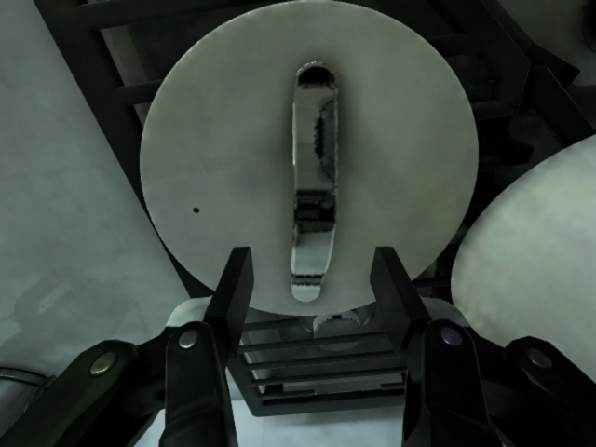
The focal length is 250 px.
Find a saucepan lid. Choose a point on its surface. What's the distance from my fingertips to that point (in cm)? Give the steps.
Where the fingertips would meet: pixel (312, 257), depth ≈ 11.5 cm
Saucepan lid: pixel (266, 111), depth ≈ 12.6 cm
Ahead = object depth - fingertip depth = 12.6 - 11.5 = 1.1 cm
Right of the fingertips ≈ -2.2 cm
Down from the fingertips ≈ -7.2 cm
Total distance = √(ahead² + right² + down²) = √(1.1² + (-2.2)² + (-7.2)²) = 7.6 cm
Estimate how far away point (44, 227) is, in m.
0.24
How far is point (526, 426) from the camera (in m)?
0.07
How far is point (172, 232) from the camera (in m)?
0.17
